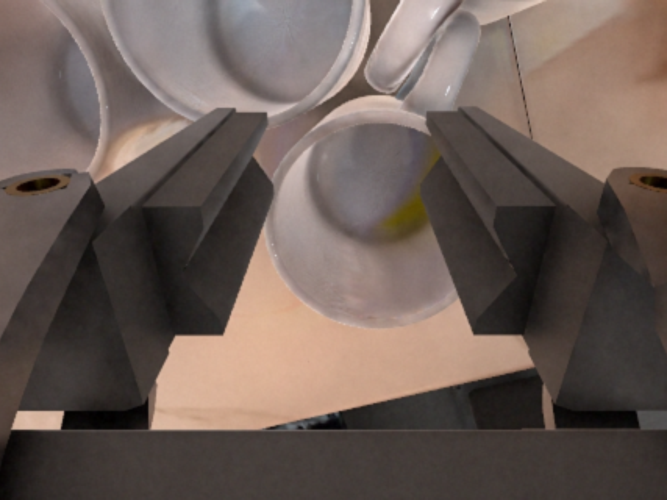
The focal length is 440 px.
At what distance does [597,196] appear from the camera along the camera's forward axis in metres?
0.055

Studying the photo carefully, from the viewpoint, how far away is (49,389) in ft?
0.181

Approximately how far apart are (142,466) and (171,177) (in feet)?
0.164

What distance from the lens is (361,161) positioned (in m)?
0.232

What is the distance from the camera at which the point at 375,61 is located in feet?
0.496

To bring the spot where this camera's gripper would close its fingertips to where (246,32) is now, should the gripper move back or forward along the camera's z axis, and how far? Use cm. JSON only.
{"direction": "forward", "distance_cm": 10.5}

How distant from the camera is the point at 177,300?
6.4cm

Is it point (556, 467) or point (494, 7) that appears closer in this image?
point (556, 467)

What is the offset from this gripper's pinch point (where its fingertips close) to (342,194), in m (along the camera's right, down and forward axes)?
(0.002, -0.007, 0.131)

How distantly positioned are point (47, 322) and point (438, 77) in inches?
5.33

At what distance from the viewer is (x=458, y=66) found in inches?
5.52

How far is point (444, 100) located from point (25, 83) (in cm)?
19.5

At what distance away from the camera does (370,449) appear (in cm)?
2.4

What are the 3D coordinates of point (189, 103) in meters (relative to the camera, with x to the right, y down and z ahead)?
(-0.048, -0.049, 0.150)

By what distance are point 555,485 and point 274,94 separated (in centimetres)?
22.3

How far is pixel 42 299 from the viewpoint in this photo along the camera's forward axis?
0.033 m

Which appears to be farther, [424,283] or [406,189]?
[406,189]

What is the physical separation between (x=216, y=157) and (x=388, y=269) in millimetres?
144

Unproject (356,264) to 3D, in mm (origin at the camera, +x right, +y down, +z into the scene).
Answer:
(12, 7, 214)

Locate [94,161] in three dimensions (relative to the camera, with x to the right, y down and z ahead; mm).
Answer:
(-83, -31, 156)

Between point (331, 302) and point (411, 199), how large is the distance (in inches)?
3.56

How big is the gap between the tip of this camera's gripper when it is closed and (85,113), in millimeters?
191

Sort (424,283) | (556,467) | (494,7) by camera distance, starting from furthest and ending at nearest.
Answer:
1. (424,283)
2. (494,7)
3. (556,467)

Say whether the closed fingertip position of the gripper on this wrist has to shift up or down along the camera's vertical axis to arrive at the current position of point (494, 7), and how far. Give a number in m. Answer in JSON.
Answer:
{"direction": "up", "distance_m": 0.055}

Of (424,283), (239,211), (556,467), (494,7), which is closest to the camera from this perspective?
(556,467)

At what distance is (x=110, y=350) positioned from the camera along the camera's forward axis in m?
0.052
